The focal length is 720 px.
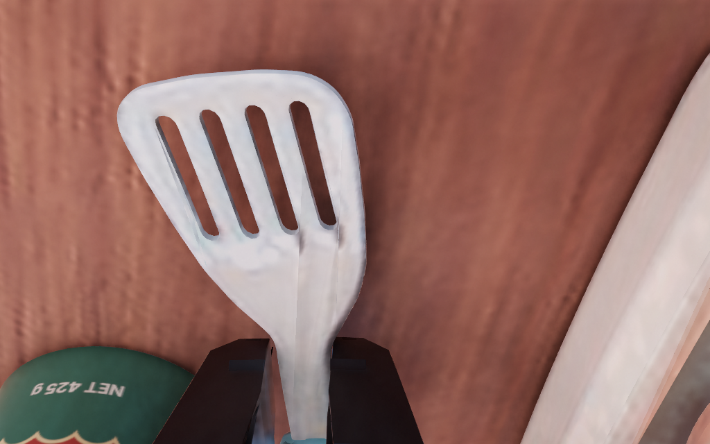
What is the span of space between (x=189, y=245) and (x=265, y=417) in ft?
0.116

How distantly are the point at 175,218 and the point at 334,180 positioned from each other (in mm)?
29

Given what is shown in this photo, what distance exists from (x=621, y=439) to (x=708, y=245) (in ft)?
0.168

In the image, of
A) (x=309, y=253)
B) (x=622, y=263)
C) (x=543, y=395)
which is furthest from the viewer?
(x=543, y=395)

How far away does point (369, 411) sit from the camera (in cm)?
12.5

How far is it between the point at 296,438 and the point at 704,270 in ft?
0.288

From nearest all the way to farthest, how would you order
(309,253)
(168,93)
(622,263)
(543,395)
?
(168,93) < (309,253) < (622,263) < (543,395)

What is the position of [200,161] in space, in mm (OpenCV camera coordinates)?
(-25, -10, 118)

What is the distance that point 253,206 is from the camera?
0.125m

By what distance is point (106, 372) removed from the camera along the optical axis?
0.571 ft

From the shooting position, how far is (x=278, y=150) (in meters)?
0.117

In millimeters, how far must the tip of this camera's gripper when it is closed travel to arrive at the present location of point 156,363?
50

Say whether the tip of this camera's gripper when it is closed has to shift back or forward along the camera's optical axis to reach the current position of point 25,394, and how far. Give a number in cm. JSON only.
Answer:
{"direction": "forward", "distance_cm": 2.0}

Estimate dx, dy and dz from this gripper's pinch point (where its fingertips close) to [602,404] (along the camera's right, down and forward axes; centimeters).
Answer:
(6.5, 1.0, 0.8)

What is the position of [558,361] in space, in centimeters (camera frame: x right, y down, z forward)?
(5.0, 3.4, 17.8)

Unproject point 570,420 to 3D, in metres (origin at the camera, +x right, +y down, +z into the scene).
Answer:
(0.050, 0.046, 0.168)

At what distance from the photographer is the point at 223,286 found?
13.6 cm

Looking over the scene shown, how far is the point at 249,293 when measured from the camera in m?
0.137

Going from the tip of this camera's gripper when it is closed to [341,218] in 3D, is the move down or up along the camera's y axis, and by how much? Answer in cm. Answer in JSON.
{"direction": "up", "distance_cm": 3.1}

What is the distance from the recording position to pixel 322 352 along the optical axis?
0.143 m

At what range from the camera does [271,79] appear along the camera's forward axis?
10.8cm

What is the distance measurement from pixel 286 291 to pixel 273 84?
4.4 centimetres

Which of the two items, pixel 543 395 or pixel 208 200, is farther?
pixel 543 395

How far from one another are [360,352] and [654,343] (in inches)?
2.30

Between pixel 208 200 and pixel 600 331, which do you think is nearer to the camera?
pixel 208 200

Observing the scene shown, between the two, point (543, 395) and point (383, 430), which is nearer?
point (383, 430)

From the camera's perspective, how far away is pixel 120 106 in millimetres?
111
